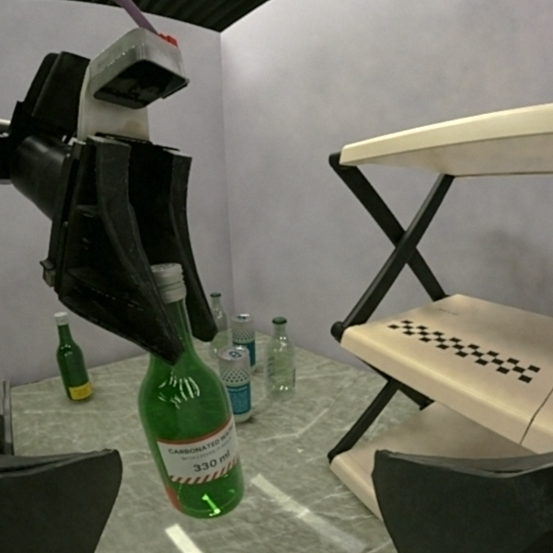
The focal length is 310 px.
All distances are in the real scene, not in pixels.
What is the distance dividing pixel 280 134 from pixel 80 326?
709mm

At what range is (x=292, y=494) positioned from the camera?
1.177 feet

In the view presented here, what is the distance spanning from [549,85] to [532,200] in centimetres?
20.1

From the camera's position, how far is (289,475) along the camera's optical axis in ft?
1.300

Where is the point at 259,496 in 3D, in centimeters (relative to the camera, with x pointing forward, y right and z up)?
(35.6, -1.6, -30.0)

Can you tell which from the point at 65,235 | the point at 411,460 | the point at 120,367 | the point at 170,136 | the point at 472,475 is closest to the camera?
the point at 472,475

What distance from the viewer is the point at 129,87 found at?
130mm

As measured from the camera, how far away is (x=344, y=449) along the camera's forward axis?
410 mm

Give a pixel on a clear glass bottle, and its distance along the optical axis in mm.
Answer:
(284, 372), 565 mm

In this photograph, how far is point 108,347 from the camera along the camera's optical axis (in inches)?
28.82

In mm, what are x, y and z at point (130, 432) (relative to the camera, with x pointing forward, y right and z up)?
(464, -249, -281)

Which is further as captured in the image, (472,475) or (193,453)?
(193,453)

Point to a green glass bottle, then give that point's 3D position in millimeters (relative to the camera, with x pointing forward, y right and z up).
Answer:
(209, 480), at (172, -40, -134)

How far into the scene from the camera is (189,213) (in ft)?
2.819

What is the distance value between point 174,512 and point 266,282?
64.9cm

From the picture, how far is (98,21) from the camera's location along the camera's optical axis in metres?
0.550

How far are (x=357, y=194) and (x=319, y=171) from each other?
0.359 meters

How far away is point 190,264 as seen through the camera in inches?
7.30

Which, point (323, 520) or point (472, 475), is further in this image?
point (323, 520)
